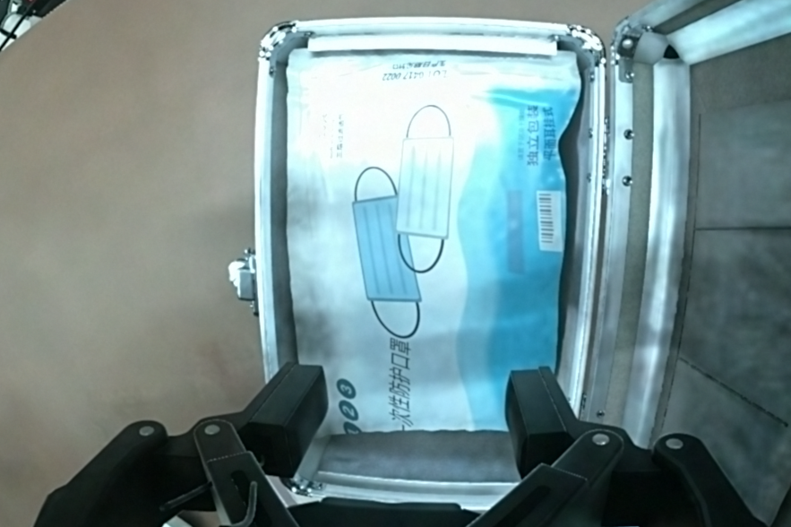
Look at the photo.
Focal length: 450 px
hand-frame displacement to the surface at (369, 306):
0.03 m to the left; 0.01 m up; 0.06 m forward.
